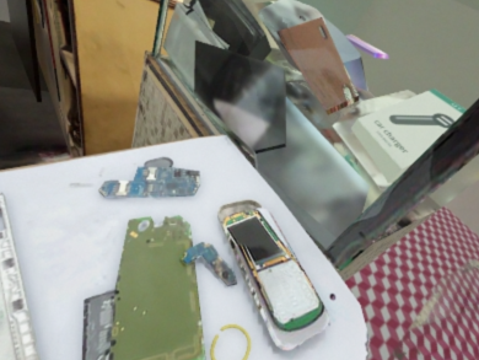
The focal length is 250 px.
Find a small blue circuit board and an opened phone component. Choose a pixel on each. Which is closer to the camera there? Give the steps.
Small blue circuit board: pixel (208, 253), depth: about 21.6 cm
Opened phone component: pixel (290, 311), depth: about 19.2 cm
Compare the depths: 19.2 < 21.6
Answer: opened phone component
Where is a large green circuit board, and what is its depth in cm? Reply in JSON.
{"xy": [162, 337], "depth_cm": 16.7}
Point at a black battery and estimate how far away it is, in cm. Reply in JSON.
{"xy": [102, 304], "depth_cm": 17.2}
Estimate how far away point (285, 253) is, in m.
0.226
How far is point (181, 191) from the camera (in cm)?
25.7
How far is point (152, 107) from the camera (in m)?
0.472
